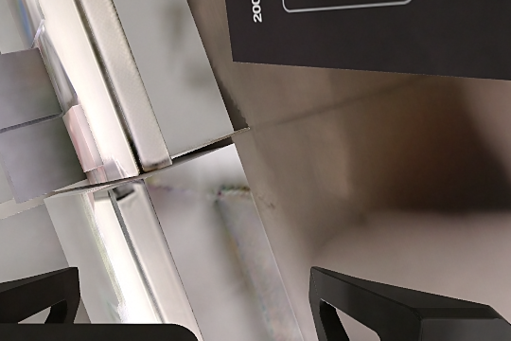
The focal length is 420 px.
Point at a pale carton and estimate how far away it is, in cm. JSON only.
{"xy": [33, 163], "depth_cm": 54.2}
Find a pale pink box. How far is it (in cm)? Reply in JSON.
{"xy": [77, 124], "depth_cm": 49.0}
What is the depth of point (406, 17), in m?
0.18
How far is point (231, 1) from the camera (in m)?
0.27
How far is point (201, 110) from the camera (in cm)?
49.6
